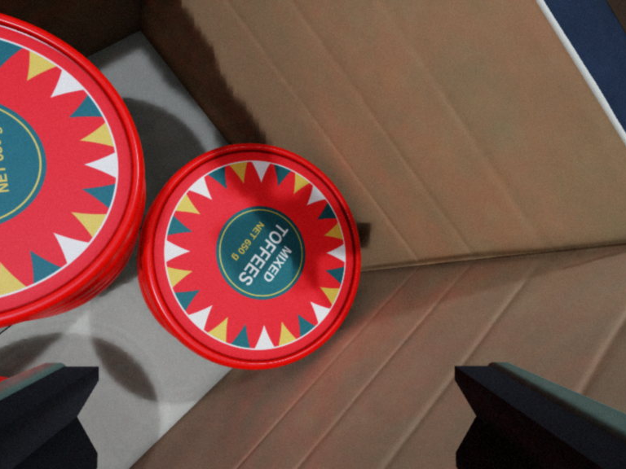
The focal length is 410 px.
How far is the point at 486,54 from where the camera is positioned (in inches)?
10.98

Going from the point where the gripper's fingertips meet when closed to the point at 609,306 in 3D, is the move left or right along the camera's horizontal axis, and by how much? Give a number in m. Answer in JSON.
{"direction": "right", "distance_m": 0.181}

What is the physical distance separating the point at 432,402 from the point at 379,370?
0.249 feet

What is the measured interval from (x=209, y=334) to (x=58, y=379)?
33.0cm

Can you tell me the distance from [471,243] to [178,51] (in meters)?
0.460

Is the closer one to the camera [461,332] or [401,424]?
[401,424]

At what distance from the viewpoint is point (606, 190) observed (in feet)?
0.924

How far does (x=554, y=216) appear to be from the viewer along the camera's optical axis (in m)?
0.321

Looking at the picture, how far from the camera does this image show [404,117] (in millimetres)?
359

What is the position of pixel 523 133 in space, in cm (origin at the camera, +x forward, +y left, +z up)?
(29.6, -14.6, 7.1)

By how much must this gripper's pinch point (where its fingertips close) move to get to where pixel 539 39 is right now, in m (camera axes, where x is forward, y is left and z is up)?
(0.152, -0.143, 0.156)

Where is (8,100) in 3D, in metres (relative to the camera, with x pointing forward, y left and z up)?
(0.292, 0.231, 0.101)

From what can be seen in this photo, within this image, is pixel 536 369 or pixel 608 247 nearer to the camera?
pixel 536 369

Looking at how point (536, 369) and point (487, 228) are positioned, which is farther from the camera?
point (487, 228)

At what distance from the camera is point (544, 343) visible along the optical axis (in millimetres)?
254

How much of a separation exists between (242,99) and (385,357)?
0.362 meters

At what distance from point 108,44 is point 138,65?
47mm

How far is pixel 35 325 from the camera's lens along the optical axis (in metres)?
0.487

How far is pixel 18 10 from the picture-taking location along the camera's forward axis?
0.408 m

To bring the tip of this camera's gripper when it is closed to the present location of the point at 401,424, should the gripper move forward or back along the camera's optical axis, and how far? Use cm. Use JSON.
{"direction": "forward", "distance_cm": 16.8}

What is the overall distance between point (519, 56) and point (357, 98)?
148 millimetres

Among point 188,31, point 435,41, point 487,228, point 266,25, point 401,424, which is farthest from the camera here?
point 188,31

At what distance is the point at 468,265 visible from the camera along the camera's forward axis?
0.408 m

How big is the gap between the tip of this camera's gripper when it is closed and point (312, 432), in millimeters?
253

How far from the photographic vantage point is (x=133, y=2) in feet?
1.736

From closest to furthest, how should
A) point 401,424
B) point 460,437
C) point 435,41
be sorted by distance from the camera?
point 460,437 < point 401,424 < point 435,41

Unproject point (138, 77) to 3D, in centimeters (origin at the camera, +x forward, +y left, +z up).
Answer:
(58.6, 26.0, 23.3)
